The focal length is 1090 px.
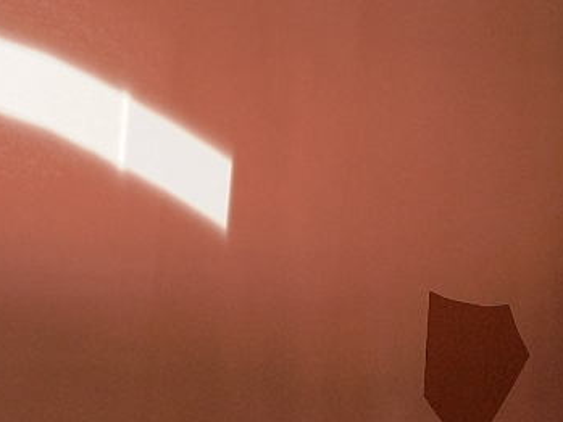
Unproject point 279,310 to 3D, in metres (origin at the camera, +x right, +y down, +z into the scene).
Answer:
(0.000, 0.004, 0.040)

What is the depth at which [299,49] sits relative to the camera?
0.039 meters

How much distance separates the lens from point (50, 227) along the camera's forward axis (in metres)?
0.040

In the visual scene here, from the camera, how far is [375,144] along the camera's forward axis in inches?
1.57

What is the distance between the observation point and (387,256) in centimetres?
4.1

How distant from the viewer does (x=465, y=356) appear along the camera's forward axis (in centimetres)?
4.2

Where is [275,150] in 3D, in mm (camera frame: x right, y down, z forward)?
(0, -2, 39)

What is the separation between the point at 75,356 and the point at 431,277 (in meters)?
0.014

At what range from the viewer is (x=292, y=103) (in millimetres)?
39

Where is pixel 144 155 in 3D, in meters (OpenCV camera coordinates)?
(-0.005, -0.002, 0.039)

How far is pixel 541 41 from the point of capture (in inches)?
1.66

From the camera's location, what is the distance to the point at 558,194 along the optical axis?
4.4 centimetres

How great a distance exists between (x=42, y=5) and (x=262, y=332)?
0.014m

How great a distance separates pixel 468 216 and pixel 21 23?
18 millimetres

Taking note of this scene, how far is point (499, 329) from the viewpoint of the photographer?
0.141 feet
